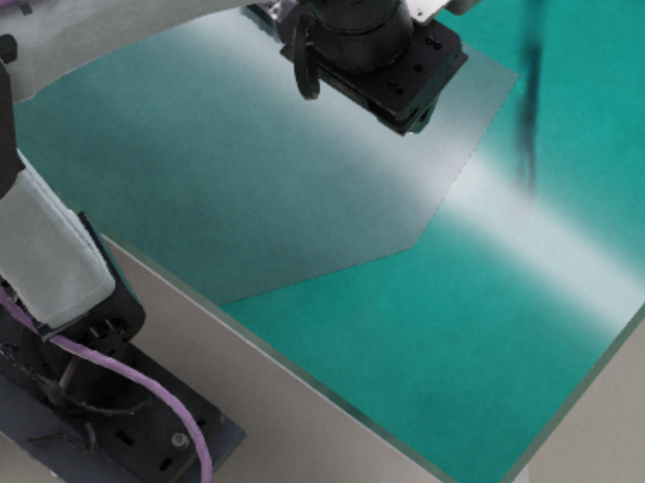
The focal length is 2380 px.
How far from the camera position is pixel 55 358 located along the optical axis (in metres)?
1.57

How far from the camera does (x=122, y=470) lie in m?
1.65

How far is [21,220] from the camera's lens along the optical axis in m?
1.40

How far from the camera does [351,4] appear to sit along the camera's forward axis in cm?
138.2

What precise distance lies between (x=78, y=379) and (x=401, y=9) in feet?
1.10

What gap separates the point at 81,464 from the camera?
165.2 cm

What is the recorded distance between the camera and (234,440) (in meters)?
1.65

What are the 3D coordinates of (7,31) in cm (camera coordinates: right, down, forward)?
(-16.4, -11.0, 124.7)

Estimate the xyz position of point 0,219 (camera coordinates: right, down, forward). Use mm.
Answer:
(-186, -13, 1386)

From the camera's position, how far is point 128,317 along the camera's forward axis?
1.54m

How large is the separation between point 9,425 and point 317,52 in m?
0.38

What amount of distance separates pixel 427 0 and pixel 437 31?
0.069 feet

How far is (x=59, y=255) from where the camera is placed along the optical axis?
145.6 centimetres

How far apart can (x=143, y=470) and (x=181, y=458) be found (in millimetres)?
26

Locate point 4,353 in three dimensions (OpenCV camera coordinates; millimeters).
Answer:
(-212, 74, 1605)

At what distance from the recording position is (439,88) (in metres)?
1.48
